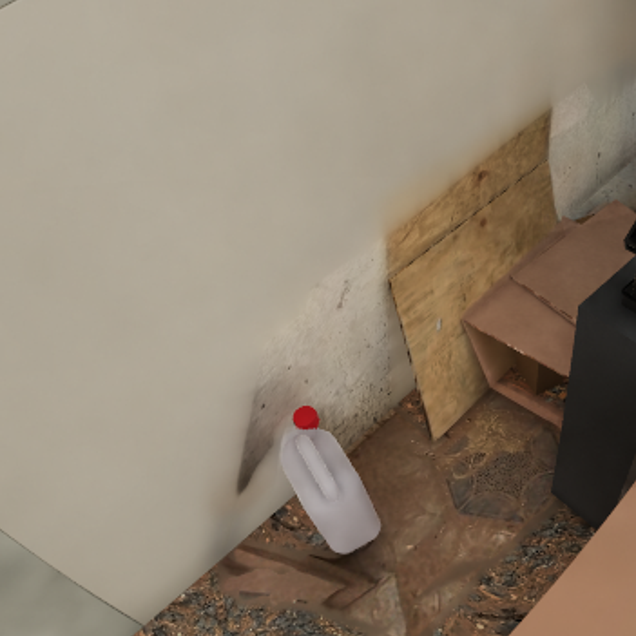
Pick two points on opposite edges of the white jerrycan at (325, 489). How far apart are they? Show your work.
True size ≈ 10.5 cm
Edges: (302, 503), (356, 472)
Size in the image = sqrt((356 - 302)^2 + (503 - 472)^2) = 62 px
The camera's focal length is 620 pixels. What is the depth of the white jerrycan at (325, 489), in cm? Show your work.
Depth = focal length * true size / size in the image = 620 * 10.5 / 62 = 105.0 cm
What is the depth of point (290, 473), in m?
1.044
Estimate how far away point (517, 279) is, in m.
1.318
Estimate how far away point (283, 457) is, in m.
1.064
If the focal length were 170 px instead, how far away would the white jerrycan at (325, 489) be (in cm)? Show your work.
Depth = focal length * true size / size in the image = 170 * 10.5 / 62 = 28.8 cm
